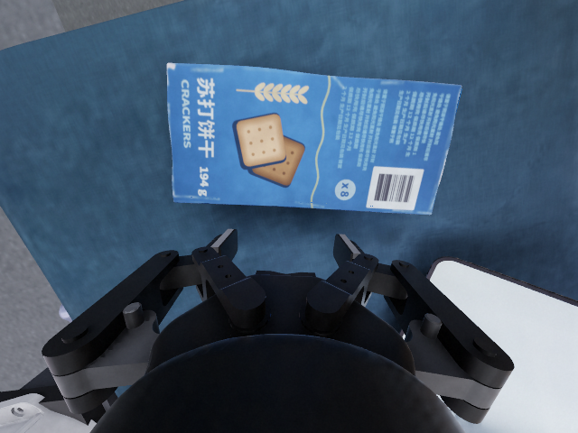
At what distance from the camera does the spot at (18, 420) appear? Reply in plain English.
The depth is 8.6 inches.

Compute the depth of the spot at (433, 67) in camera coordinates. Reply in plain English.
Estimated at 6.3 inches.

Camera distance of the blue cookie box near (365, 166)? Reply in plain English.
The blue cookie box near (365, 166) sits about 5.2 inches away.

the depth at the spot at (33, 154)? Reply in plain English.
6.7 inches from the camera.

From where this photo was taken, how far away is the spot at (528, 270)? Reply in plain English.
I'd say 8.2 inches.

